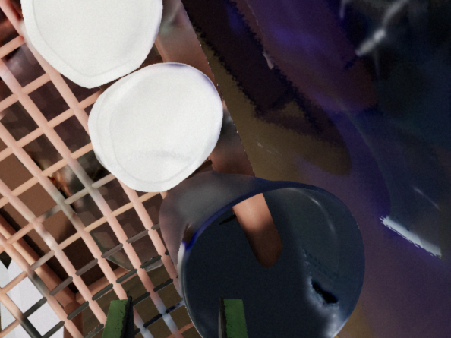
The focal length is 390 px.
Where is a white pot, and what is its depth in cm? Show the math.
Pixel: (144, 143)
Edge pixels: (109, 171), (205, 74)
Apparent size = √((205 − 109)² + (171 − 74)²) = 136 px
Real size ≈ 6.4 cm
Distance = focal length × real size / apparent size = 390 × 6.4 / 136 = 18.4 cm
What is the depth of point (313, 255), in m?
0.22
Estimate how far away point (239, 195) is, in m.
0.17
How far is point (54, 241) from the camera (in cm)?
22.4
